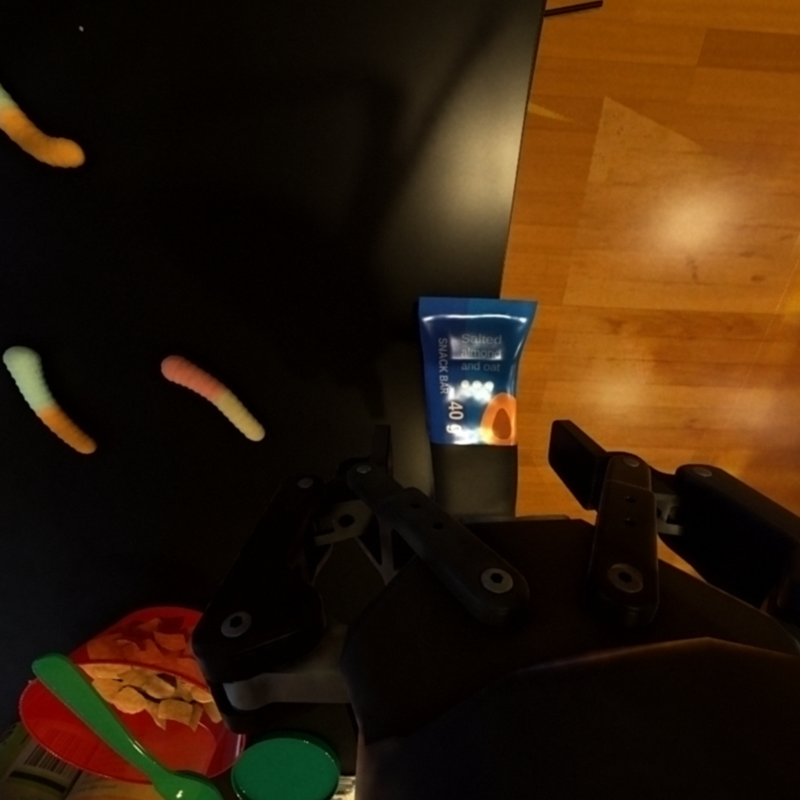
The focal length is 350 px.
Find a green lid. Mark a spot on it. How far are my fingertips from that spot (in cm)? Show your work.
Where the fingertips would meet: at (468, 432), depth ≈ 16.8 cm
Green lid: at (287, 773), depth ≈ 29.5 cm
Forward = object depth - fingertip depth = 29.5 - 16.8 = 12.7 cm
Right of the fingertips ≈ -12.7 cm
Down from the fingertips ≈ 29.0 cm
Total distance = sqrt(forward^2 + right^2 + down^2) = sqrt(12.7^2 + (-12.7)^2 + 29.0^2) = 34.1 cm
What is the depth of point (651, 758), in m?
0.029
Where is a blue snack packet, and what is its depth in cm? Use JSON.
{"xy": [481, 396], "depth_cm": 16.0}
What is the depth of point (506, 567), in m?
0.071
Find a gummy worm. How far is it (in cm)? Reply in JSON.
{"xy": [196, 377], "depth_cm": 16.0}
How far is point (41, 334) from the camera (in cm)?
16.1
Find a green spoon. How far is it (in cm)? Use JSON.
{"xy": [178, 792], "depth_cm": 22.0}
